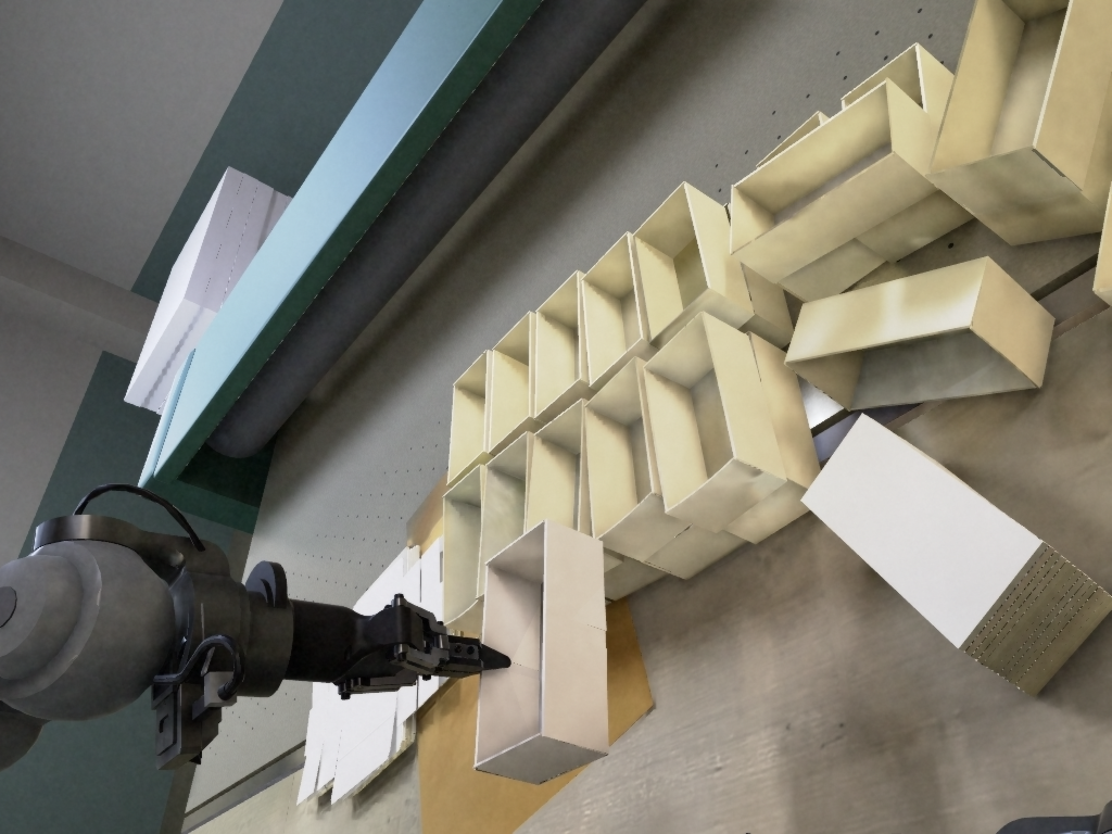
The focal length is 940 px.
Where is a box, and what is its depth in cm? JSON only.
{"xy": [721, 444], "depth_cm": 76.5}
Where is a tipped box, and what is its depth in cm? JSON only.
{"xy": [946, 338], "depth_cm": 68.5}
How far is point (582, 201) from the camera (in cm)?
131.7
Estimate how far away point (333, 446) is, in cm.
184.7
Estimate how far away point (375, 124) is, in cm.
150.6
